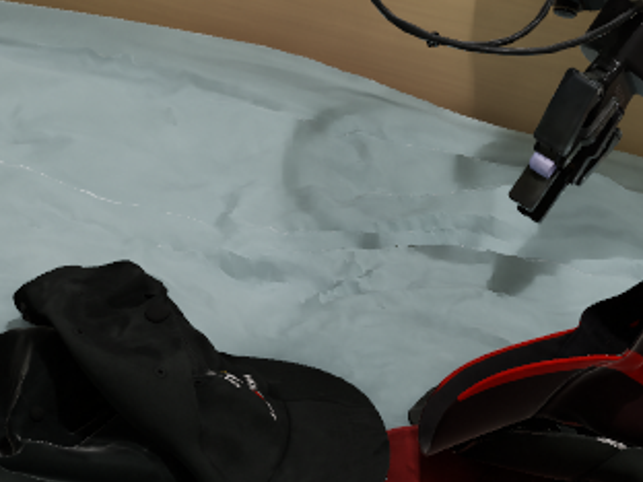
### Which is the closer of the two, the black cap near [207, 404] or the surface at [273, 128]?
black cap near [207, 404]

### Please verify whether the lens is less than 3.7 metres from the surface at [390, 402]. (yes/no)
Yes.

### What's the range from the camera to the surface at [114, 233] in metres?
1.59

